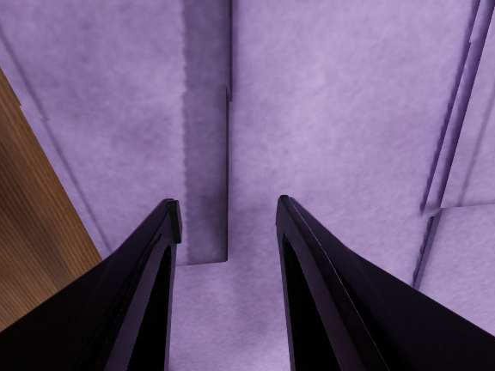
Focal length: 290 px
- What distance along the pointing axis separates the jaws from the spot at (13, 13)? Use cm.
= 2.2
- How far from the tips of my gripper is the spot at (459, 3)? Use cm.
= 9.8
- Measured only along the gripper's pointing direction, how far away from the fingertips is the spot at (247, 277)? Use cm.
= 1.5
- gripper has to go left to reach the spot at (247, 277)?
= nope
- Is the gripper more to the left than the spot at (13, 13) is?
= nope
